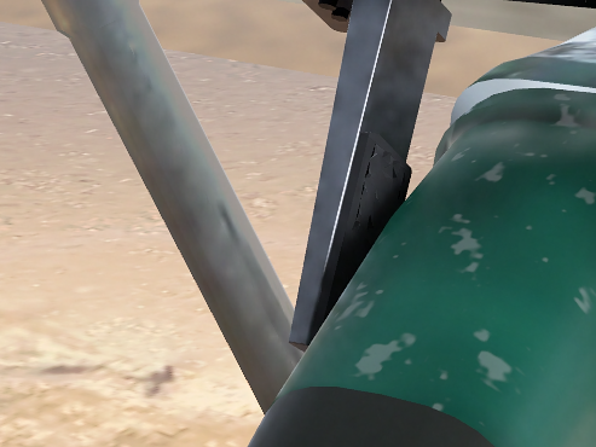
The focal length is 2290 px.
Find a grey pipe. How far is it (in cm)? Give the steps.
Position in the image: (129, 58)
Endpoints: (156, 205), (223, 169)
Size in the image = sqrt((223 - 156)^2 + (205 - 169)^2) = 76 px
True size ≈ 3.4 cm
Distance = focal length * true size / size in the image = 2290 * 3.4 / 76 = 102.4 cm
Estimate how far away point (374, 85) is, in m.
0.456
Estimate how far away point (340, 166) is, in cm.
45.1
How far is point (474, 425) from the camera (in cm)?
37.5
